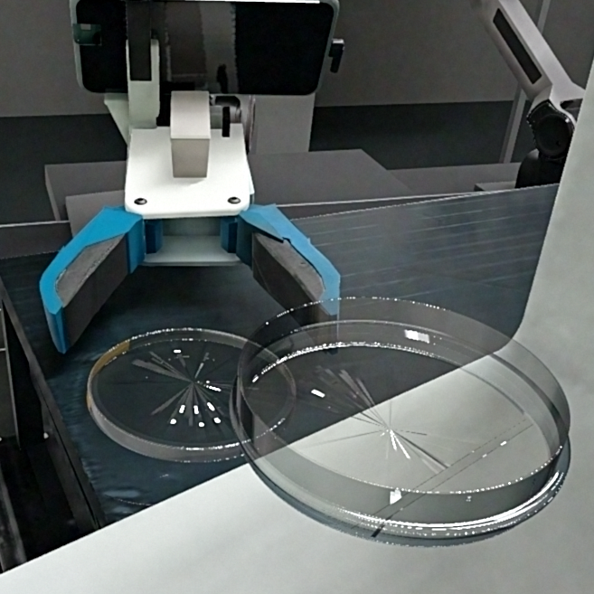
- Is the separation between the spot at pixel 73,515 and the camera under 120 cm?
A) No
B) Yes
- B)
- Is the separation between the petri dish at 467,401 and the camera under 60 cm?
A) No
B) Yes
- B)
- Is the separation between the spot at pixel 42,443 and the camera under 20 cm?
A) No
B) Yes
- A)
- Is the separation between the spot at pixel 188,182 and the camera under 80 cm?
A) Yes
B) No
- A)
